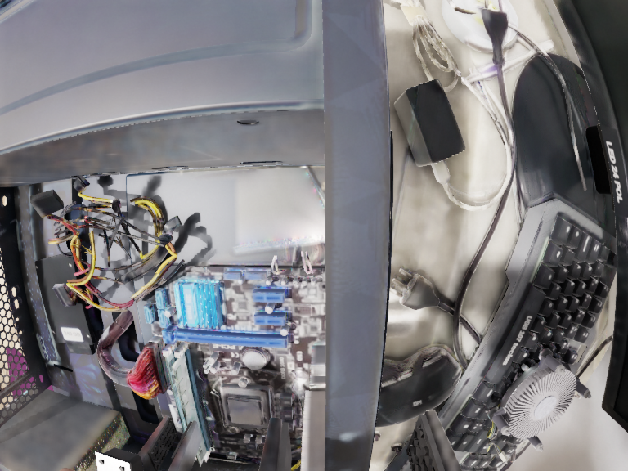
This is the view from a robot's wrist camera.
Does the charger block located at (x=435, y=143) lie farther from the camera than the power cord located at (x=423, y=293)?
No.
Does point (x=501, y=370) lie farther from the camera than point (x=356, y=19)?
Yes.
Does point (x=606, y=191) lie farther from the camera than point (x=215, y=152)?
Yes.
